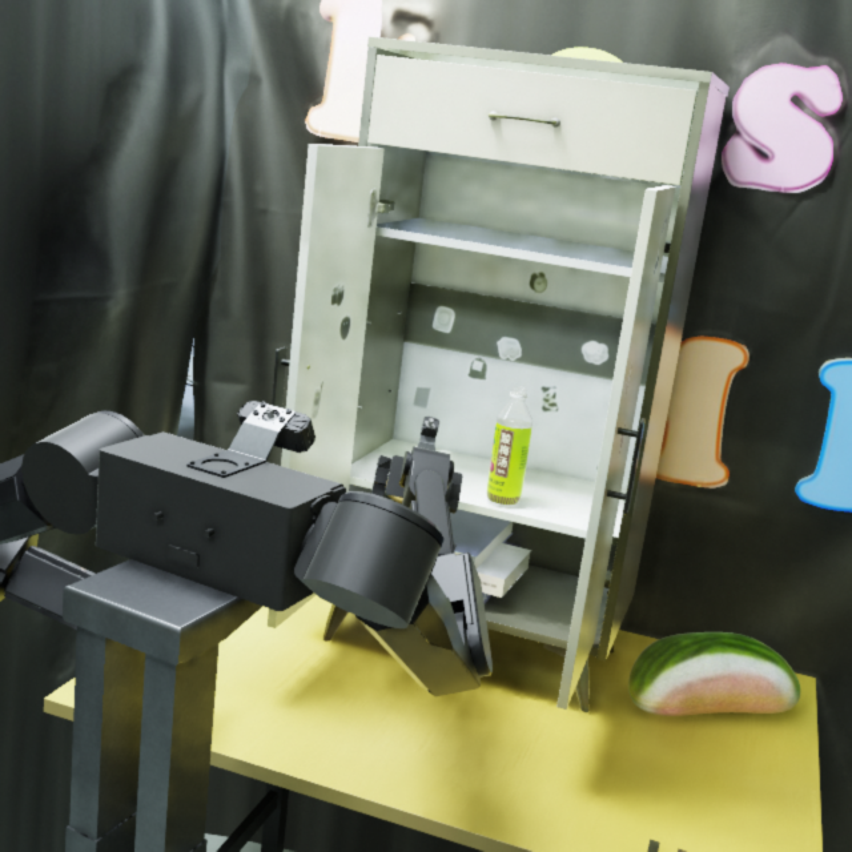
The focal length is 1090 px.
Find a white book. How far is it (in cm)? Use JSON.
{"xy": [506, 574], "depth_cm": 194.8}
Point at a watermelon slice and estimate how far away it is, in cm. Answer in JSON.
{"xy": [699, 672], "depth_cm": 188.7}
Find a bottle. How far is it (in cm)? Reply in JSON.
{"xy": [517, 426], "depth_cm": 185.4}
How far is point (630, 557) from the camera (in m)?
1.907
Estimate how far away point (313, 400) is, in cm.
174.1
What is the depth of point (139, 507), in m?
1.211
